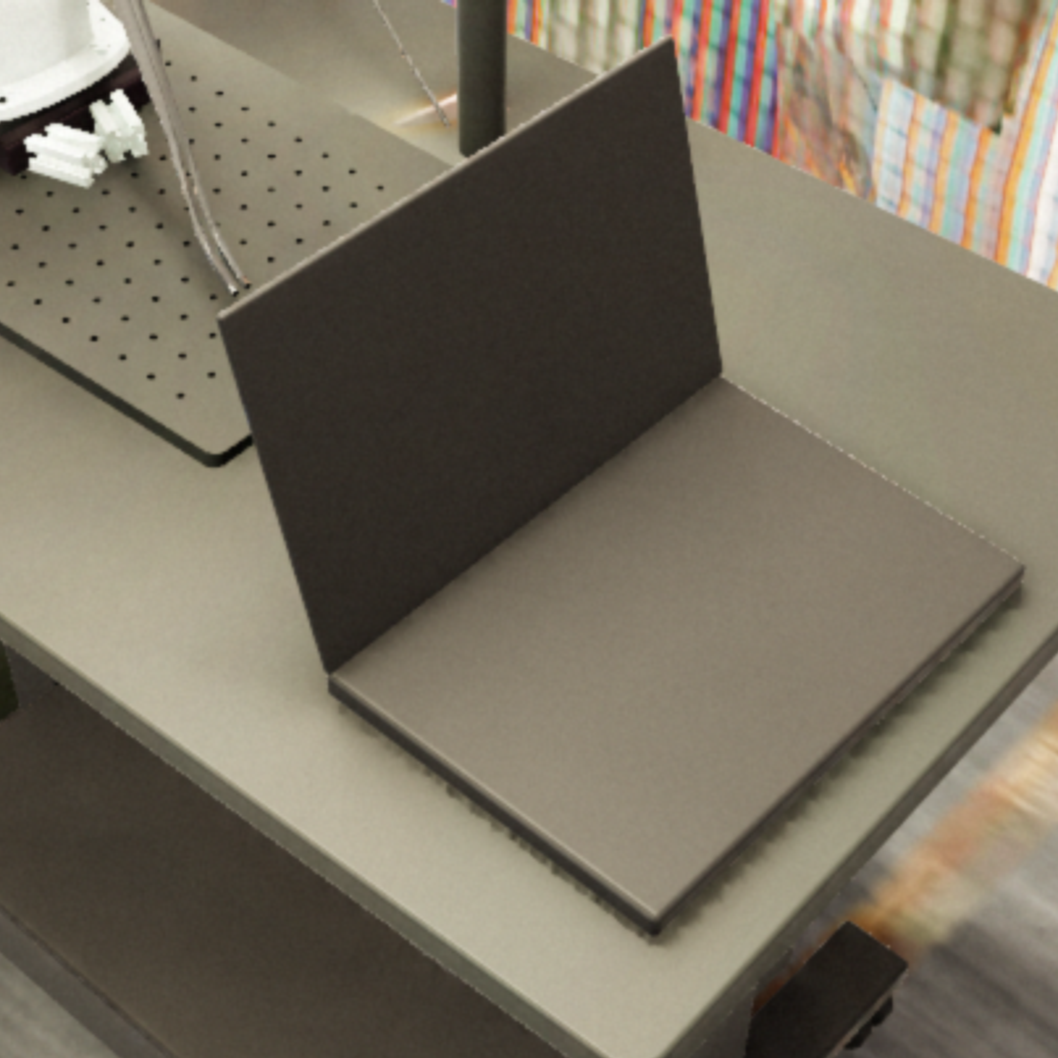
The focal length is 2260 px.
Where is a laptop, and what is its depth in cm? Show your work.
Position in the image: (452, 584)
Edges: (394, 205), (793, 803)
Span in pixels = √((793 − 394)² + (803 − 205)²) = 719 px
Actual span ≈ 37.8 cm
Distance = focal length × actual span ÷ span in pixels = 2260 × 37.8 ÷ 719 = 118.8 cm
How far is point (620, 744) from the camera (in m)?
1.219
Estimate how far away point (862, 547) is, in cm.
133.3
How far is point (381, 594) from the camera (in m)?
1.242
